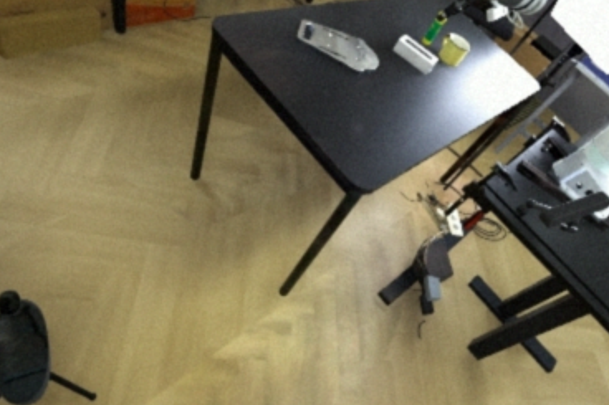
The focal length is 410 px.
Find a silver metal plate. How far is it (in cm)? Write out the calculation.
Pixel: (364, 57)
Edges: (299, 27), (377, 66)
Size in the image = √((377 − 299)² + (66 − 27)²) = 87 px
Actual size ≈ 27.5 cm
Distance from the camera = focal length × actual size ÷ size in the image = 410 × 27.5 ÷ 87 = 129.6 cm
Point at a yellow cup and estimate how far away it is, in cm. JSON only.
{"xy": [449, 55], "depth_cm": 156.7}
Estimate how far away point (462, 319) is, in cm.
187.8
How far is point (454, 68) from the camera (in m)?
1.608
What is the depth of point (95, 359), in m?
1.234
